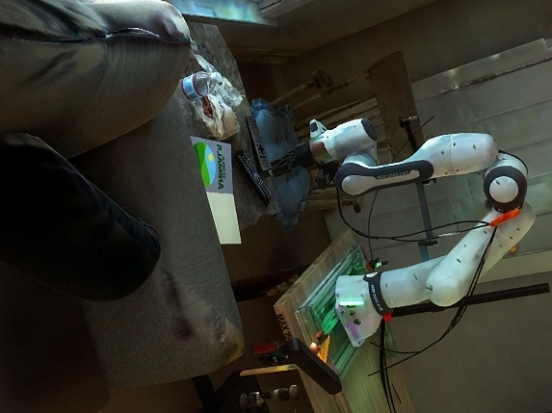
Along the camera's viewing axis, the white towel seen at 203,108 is 1.90 m out.
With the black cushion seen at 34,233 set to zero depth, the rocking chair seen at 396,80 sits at 1.48 m.
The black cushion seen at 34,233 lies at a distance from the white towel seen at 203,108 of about 0.82 m.
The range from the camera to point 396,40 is 3.51 m.
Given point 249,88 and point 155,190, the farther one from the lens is point 249,88.
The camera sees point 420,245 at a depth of 2.32 m.
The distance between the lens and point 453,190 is 3.50 m.
